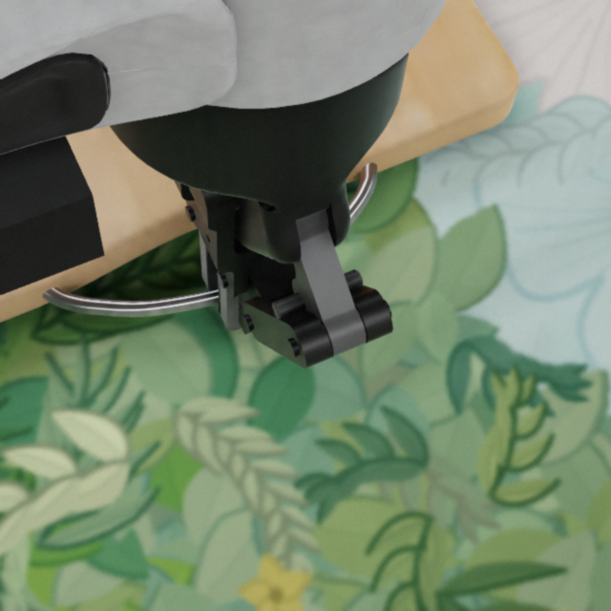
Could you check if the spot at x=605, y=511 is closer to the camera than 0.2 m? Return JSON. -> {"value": false}
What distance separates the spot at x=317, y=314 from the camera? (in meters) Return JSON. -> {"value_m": 0.34}
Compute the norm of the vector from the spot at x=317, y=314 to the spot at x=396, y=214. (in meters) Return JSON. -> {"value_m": 0.13}
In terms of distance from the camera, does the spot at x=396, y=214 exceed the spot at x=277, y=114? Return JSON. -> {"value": true}
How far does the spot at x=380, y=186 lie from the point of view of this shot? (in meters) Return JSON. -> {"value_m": 0.47}
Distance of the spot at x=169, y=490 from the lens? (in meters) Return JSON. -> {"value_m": 0.42}
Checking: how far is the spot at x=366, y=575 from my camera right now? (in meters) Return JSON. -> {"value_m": 0.41}
